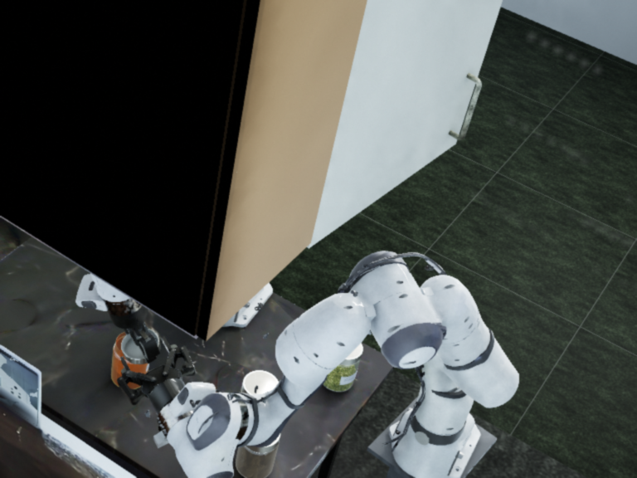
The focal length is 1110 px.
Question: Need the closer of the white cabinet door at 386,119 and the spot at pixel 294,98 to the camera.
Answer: the spot at pixel 294,98

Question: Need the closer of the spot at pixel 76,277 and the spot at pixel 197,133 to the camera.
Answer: the spot at pixel 197,133

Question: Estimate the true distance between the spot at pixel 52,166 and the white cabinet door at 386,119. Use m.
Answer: 0.54 m

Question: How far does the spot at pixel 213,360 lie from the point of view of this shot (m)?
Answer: 2.53 m

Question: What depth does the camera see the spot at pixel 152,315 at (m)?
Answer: 2.60 m

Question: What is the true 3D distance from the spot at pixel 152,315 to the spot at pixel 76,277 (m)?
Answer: 0.21 m

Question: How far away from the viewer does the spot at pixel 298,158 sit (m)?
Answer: 1.61 m

